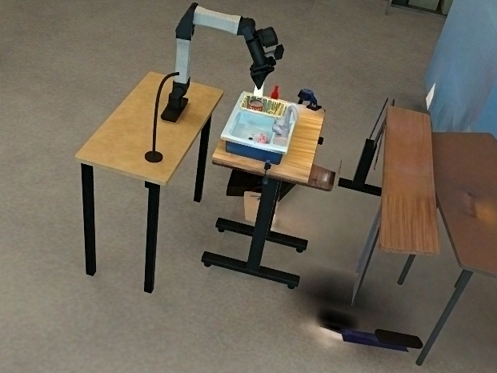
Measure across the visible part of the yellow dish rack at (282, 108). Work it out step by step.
Actual size ≈ 18.3 cm
Edges: (242, 101), (283, 111)
Size in the image = √((283 - 242)² + (111 - 101)²) = 42 px
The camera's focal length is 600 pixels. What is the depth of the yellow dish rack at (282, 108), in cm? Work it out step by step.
Depth = focal length × actual size / size in the image = 600 × 18.3 / 42 = 261.4 cm
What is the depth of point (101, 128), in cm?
248.7
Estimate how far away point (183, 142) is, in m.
2.50
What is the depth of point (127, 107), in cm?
263.6
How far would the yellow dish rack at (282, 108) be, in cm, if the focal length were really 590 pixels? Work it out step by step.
Depth = focal length × actual size / size in the image = 590 × 18.3 / 42 = 257.1 cm
